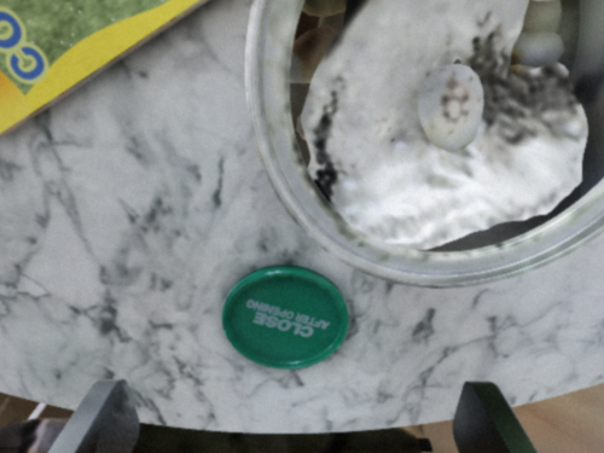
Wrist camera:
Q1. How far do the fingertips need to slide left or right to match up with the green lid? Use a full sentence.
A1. Measured sideways from the fingers, the position of the green lid is 1.0 cm to the left.

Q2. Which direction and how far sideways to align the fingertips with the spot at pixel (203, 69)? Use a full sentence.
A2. Measured left/right from the fingertips, the spot at pixel (203, 69) sits 4.8 cm to the left.

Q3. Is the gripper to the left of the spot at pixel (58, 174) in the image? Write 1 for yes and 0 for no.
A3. 0

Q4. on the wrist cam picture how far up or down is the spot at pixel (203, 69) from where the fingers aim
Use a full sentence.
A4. In the end effector's frame, the spot at pixel (203, 69)'s up/down displacement from the approach line is 7.4 cm up.

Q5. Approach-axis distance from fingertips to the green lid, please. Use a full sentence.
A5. The green lid lies ahead of the gripper tips, along the gripper axis, by 11.5 cm.

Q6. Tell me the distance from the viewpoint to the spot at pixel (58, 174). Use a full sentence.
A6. The spot at pixel (58, 174) lies at roughly 20.0 cm from the camera.

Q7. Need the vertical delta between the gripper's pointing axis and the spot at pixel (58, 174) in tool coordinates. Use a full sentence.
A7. To bring the jaws onto the spot at pixel (58, 174) vertically in the wrist view, the gripper should travel 2.1 cm up.

